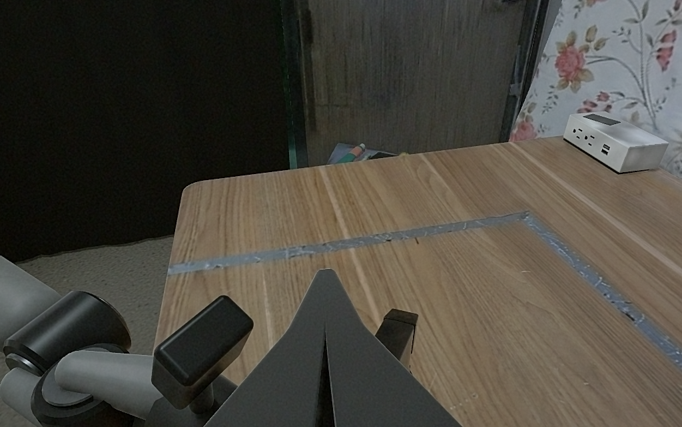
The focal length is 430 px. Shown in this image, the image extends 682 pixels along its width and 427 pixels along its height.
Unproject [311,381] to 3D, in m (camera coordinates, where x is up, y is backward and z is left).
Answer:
(-0.026, -0.066, 0.005)

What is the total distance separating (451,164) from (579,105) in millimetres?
303

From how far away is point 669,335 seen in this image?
0.40 metres

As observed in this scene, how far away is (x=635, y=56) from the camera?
0.71m

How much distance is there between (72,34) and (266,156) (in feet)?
2.72

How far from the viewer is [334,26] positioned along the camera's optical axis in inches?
68.25

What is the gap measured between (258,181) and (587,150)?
54.7 cm

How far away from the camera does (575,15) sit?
2.506 feet

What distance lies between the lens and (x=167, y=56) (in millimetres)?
1583

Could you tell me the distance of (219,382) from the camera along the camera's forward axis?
0.26 m

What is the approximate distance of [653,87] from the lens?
687 mm

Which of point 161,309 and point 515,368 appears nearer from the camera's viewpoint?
point 515,368

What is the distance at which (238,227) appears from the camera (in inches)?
22.53

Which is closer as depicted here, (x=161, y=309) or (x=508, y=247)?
(x=161, y=309)

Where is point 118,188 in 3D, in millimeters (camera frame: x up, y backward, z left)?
(107, -1829, 958)

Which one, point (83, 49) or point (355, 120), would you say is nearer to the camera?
point (83, 49)

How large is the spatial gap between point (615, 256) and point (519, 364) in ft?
0.71
